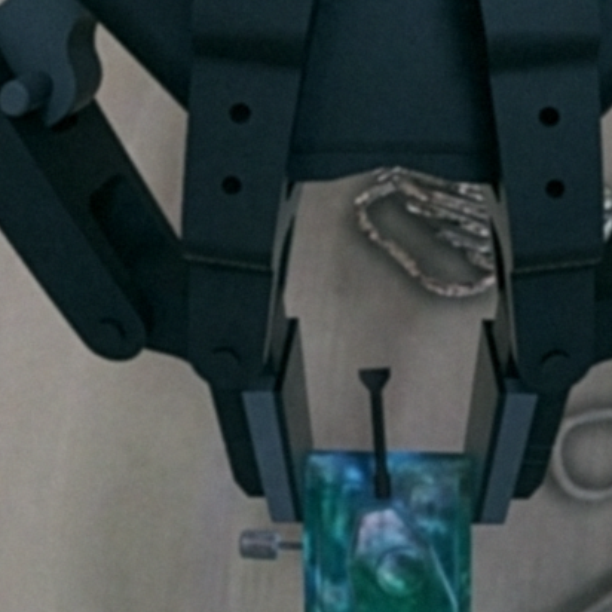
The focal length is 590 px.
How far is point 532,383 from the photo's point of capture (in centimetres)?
8.6

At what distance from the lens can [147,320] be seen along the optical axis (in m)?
0.09

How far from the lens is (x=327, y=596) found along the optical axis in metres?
0.10

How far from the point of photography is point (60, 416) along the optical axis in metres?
0.25

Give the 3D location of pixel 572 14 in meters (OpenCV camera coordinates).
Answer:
(0.025, -0.032, 0.052)

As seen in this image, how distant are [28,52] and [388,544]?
0.331 ft

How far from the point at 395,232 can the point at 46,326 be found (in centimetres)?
16.4

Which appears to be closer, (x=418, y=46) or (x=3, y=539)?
(x=418, y=46)

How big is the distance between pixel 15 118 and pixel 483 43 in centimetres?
6.0

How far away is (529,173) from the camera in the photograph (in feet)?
0.21

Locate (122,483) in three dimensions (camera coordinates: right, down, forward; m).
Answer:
(-0.079, 0.071, 0.233)

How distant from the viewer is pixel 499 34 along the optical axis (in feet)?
0.18

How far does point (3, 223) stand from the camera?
0.08 m

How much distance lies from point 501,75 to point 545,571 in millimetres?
202

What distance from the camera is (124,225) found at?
102mm

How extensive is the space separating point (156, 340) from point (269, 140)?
43 mm

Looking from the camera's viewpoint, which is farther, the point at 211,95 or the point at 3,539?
the point at 3,539

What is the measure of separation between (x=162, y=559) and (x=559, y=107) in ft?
0.72

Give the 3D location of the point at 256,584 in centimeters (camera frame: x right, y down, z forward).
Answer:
(-2.2, 10.7, 21.2)

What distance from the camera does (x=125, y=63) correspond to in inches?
12.21
